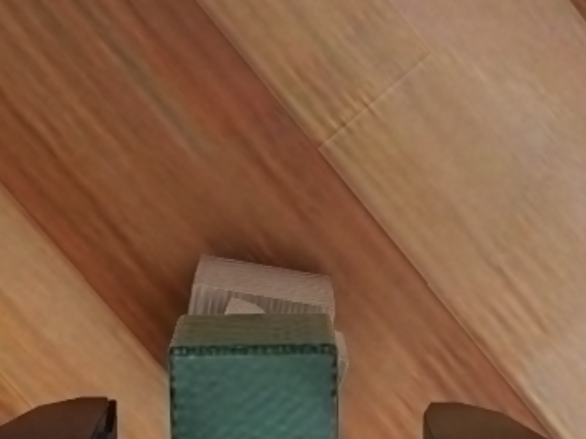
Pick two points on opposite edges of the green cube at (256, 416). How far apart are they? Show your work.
Actual span ~ 2.8 cm
Edges: (170, 418), (338, 415)
Span in the image = sqrt((338 - 170)**2 + (418 - 415)**2) = 168 px
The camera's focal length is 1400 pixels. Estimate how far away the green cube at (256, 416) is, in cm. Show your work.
Distance from the camera = focal length * actual span / span in the image = 1400 * 2.8 / 168 = 23.3 cm
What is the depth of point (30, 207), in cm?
30.7
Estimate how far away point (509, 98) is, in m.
0.301
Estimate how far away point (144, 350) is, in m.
0.315
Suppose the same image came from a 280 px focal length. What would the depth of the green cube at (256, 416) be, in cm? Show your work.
Distance from the camera = focal length * actual span / span in the image = 280 * 2.8 / 168 = 4.7 cm
